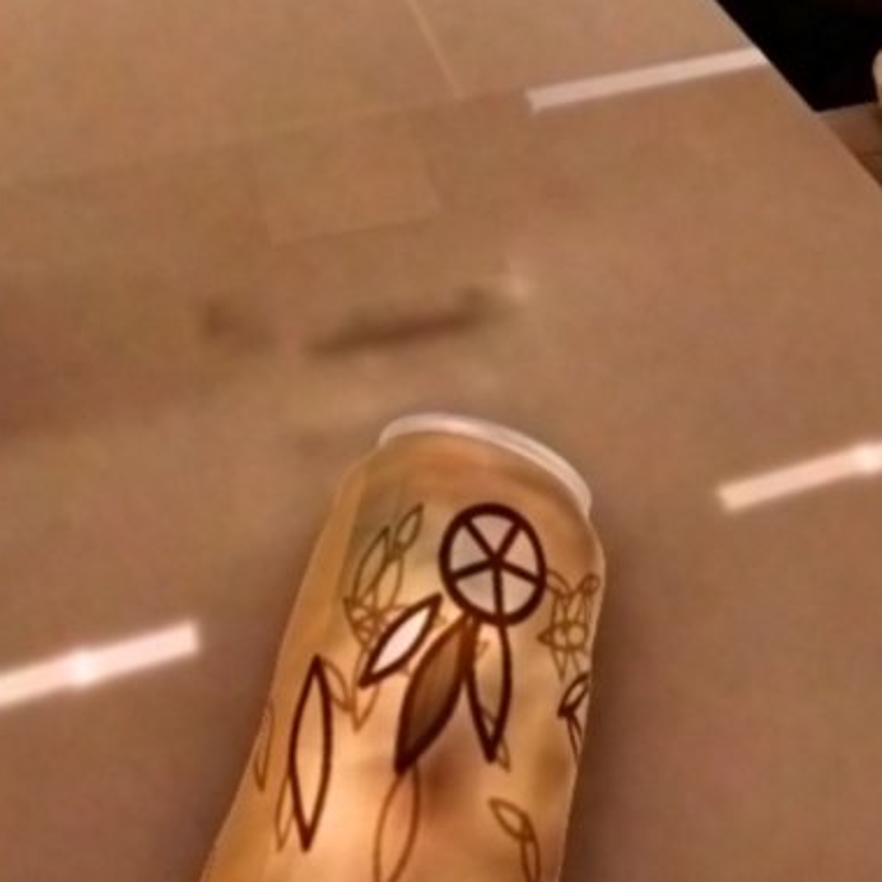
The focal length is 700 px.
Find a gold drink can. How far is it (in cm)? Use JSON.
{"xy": [359, 834], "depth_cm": 11.0}
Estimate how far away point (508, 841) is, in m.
0.112
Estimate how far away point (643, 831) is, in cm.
16.2
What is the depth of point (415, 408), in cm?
21.8
